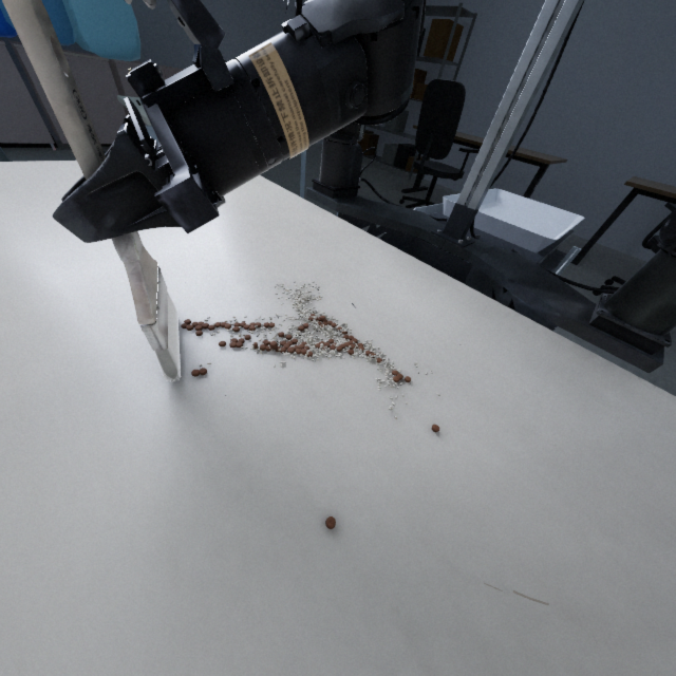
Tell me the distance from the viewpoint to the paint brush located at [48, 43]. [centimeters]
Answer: 12.0cm.
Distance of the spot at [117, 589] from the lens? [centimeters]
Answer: 14.7cm.
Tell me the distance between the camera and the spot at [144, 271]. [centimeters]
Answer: 19.9cm.
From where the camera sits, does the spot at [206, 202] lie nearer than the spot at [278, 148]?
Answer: Yes.
